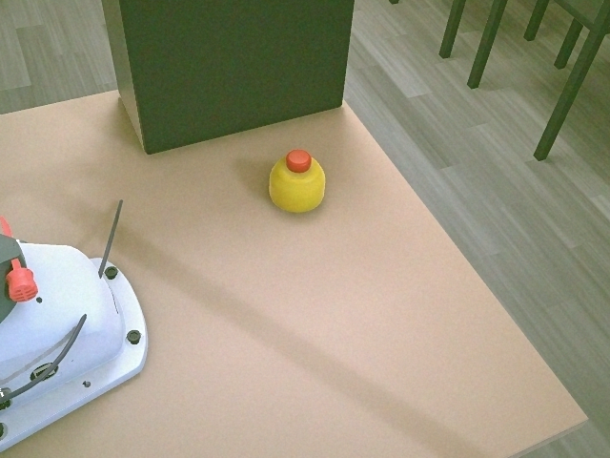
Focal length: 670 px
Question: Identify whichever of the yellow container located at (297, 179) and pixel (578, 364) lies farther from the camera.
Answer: pixel (578, 364)

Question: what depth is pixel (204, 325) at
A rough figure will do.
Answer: 64 cm

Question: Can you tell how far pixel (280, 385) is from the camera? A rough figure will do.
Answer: 60 cm

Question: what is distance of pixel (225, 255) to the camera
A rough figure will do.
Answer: 70 cm

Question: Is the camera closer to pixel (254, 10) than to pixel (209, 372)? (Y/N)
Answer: N

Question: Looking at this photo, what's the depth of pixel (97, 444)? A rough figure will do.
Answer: 56 cm

